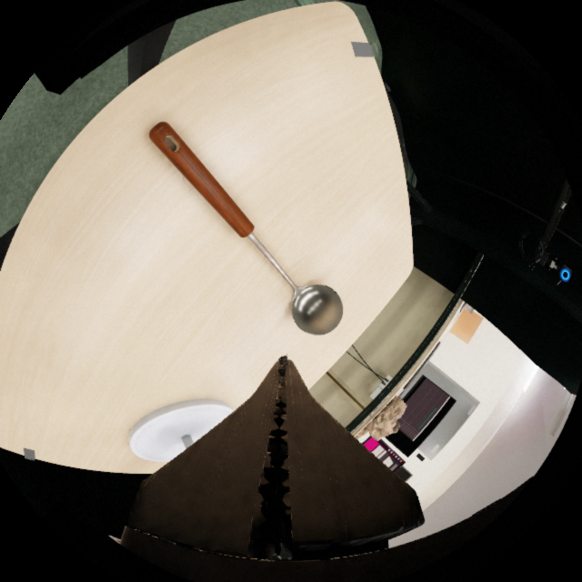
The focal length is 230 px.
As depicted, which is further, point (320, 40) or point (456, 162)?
point (456, 162)

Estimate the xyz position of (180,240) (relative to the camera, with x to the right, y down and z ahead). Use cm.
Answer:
(-9.8, -4.5, 18.6)

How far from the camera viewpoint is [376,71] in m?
0.189

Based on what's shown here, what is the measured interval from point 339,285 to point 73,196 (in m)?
0.363

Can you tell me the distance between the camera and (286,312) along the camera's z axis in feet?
1.073

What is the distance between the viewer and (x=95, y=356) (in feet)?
0.577

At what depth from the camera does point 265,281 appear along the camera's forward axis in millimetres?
273

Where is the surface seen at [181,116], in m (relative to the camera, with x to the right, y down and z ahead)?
(-0.084, -0.134, 0.129)

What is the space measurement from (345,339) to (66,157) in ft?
1.769

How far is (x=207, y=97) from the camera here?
0.429ft

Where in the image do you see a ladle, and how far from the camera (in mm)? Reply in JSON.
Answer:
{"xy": [314, 305], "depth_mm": 333}

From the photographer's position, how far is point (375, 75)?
19.2 cm

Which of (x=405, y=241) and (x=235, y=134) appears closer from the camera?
(x=235, y=134)

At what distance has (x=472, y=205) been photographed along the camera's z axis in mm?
1121

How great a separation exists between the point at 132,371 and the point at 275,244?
0.736 feet

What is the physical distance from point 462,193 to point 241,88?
160.1 centimetres

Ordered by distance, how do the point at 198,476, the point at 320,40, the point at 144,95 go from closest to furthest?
the point at 198,476 < the point at 144,95 < the point at 320,40

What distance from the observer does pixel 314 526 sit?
0.019 meters
